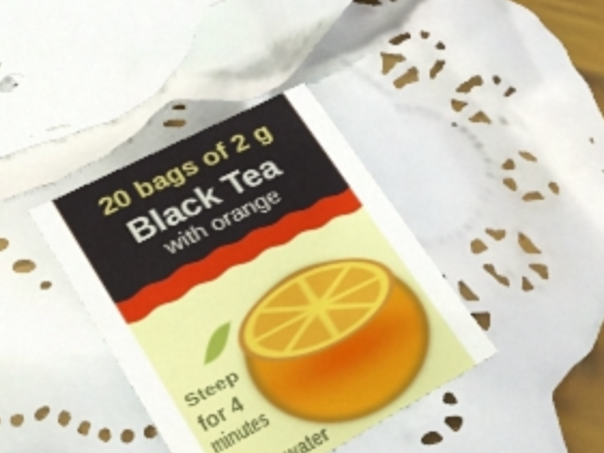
Is point (x=577, y=226) out past 500 millimeters from the camera? (yes/no)
No
Please determine how far apart the tea bag packet at pixel (x=265, y=239) and point (x=84, y=194) are. I need it in millimeters.
32 millimeters
What's the camera depth reading for the tea bag packet at pixel (x=265, y=239)? I need it in millimeters.
220 millimeters
Which one is more in the foreground, point (x=600, y=67) or point (x=271, y=243)?
Point (x=271, y=243)
Camera-to-point (x=435, y=413) range? I need it in millimeters.
210 millimeters
depth of point (x=84, y=194)
I need it in millimeters.
222 millimeters
Could you estimate how far point (x=134, y=93) is from the camera? I need it in millimeters.
234 millimeters
